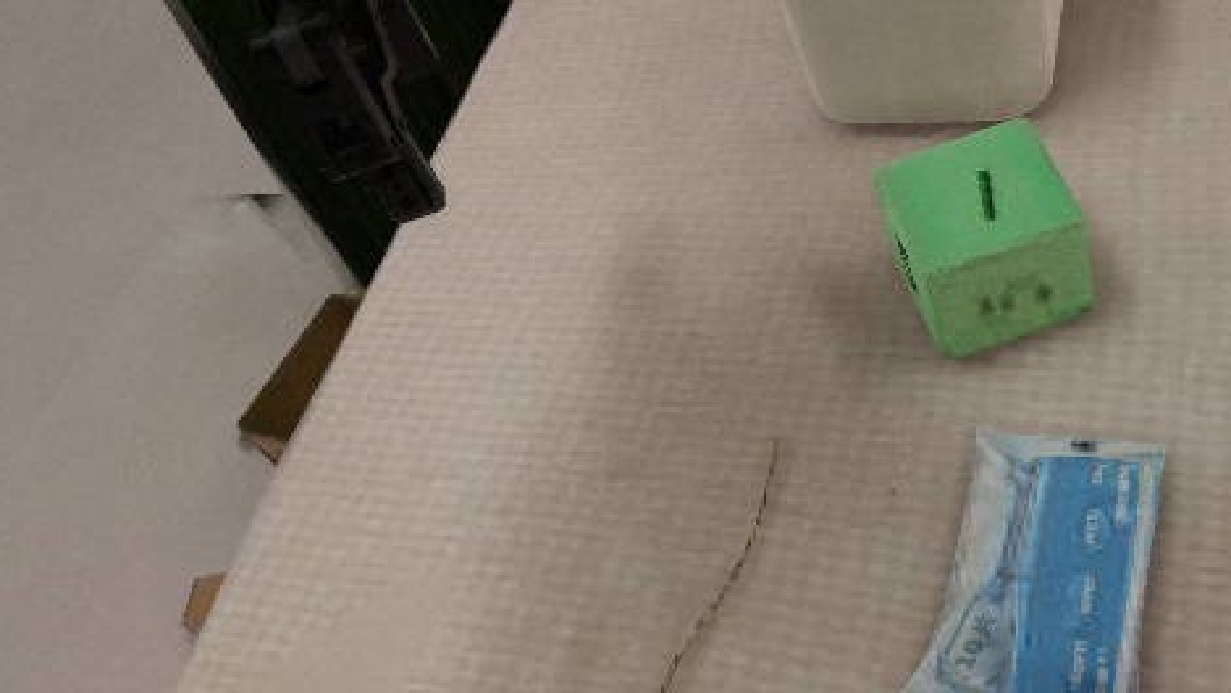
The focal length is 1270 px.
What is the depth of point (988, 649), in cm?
47.0
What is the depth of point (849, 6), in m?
0.64
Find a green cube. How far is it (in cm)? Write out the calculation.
Location: (969, 237)
Edges: (954, 139), (1023, 335)
Apparent size = √((1023 − 954)² + (335 − 139)²) = 208 px
Actual size ≈ 9.4 cm
Distance from the camera = focal length × actual size ÷ apparent size = 1270 × 9.4 ÷ 208 = 57.4 cm
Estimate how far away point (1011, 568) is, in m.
0.49
